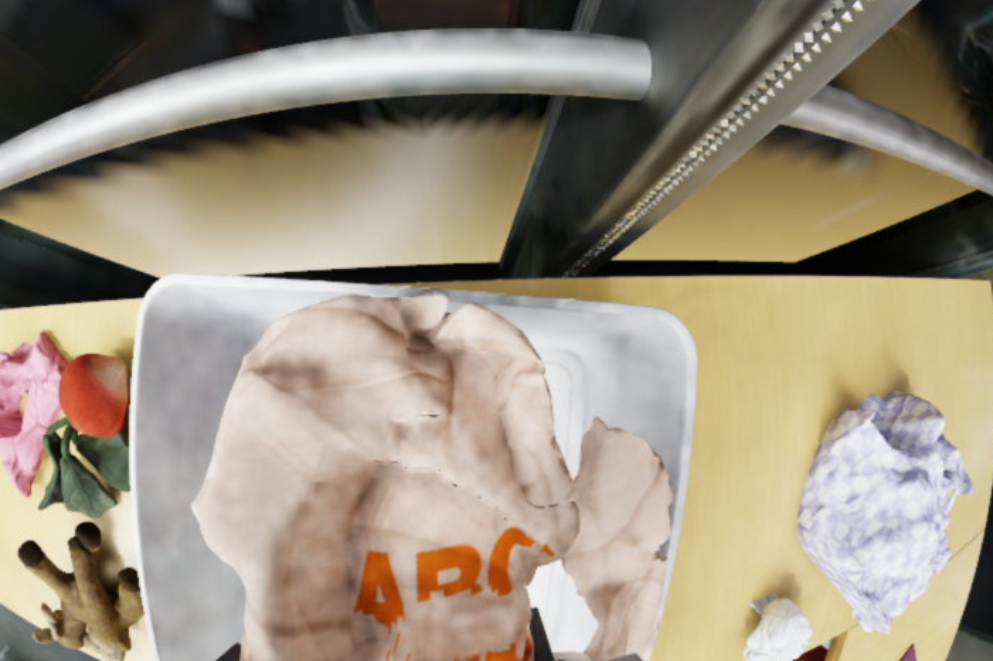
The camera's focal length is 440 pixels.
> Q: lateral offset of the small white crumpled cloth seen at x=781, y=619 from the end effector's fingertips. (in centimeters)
Looks like 31.3 centimeters right.
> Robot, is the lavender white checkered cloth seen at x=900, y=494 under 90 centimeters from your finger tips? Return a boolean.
true
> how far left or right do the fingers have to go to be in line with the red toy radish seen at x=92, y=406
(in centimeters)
About 30.9 centimeters left, I think.
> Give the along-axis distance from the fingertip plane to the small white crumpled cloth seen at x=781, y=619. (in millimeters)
139 millimeters or so.
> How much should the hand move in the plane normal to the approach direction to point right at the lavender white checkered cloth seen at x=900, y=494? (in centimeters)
The gripper should go 40.9 centimeters right and 3.2 centimeters down.
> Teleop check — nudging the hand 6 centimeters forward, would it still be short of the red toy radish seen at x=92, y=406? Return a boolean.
true
